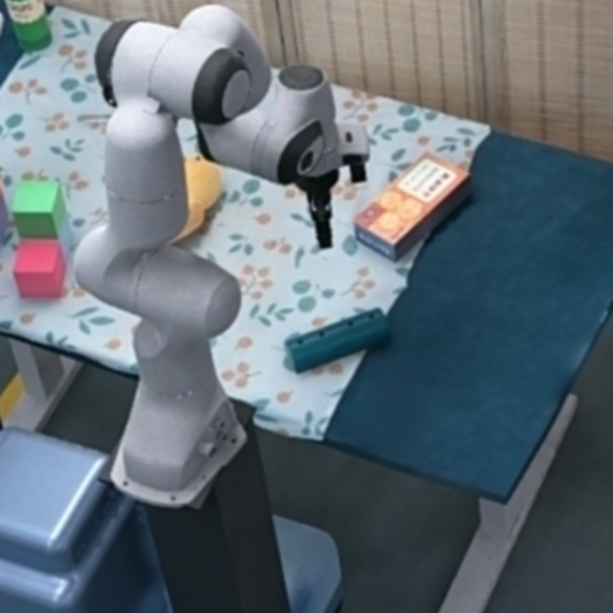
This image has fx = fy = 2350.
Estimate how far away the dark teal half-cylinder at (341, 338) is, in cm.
393.2
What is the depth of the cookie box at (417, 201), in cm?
416.7
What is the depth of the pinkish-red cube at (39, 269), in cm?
402.9
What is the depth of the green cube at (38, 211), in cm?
397.1
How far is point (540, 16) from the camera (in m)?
4.189
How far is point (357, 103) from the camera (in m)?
4.254
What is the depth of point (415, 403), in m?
3.820
